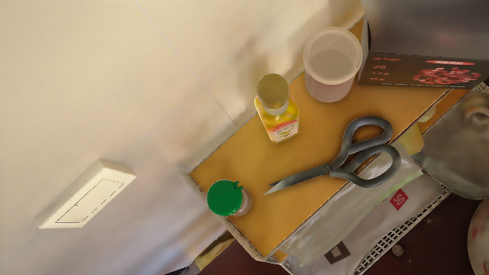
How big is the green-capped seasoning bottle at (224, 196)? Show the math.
Actual size ≈ 4.1 cm
Endpoints: (223, 216), (225, 179)
Apparent size = √((225 − 223)² + (216 − 179)²) = 37 px
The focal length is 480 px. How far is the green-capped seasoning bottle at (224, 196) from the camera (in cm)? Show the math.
Distance from the camera = focal length × actual size / apparent size = 480 × 4.1 / 37 = 53.2 cm
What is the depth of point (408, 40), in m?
0.511
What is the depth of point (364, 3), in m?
0.489
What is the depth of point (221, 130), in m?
0.666
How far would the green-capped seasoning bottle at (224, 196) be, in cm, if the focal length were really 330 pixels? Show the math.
Distance from the camera = focal length × actual size / apparent size = 330 × 4.1 / 37 = 36.6 cm
